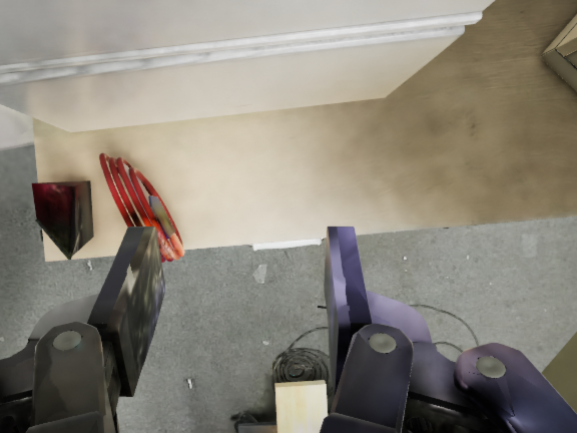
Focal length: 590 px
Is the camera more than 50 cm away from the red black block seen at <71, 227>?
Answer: Yes
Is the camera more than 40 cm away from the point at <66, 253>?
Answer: Yes
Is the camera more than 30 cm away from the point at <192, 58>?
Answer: Yes
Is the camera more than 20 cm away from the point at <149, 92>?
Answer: Yes
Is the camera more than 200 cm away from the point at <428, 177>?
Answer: No
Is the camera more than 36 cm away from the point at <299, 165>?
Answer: Yes
